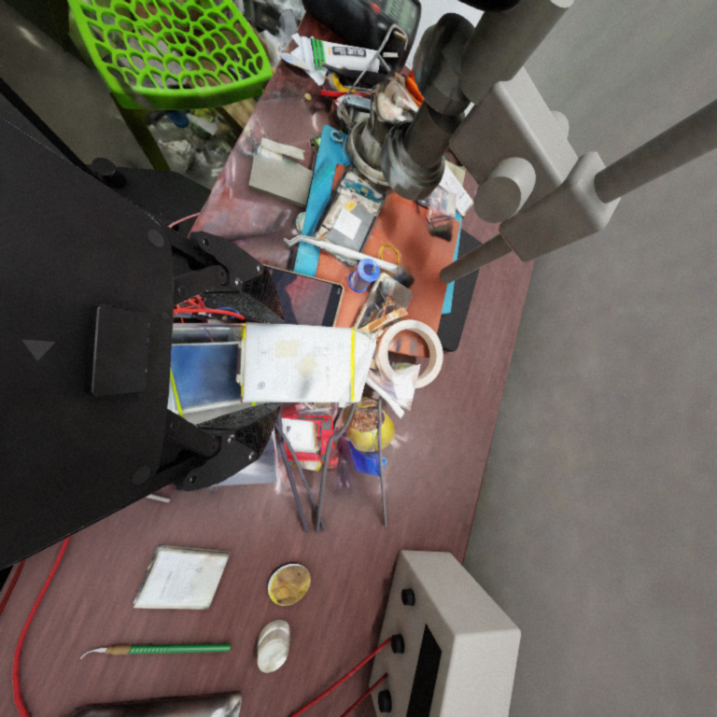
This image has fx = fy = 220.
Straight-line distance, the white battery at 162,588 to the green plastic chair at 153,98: 106 cm.
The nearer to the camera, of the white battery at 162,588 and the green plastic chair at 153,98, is the white battery.
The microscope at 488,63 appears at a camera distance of 16 cm.
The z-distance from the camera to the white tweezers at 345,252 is 31 cm.
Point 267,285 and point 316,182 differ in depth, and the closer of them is point 267,285.
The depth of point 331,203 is 31 cm.
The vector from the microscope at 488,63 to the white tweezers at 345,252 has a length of 20 cm.
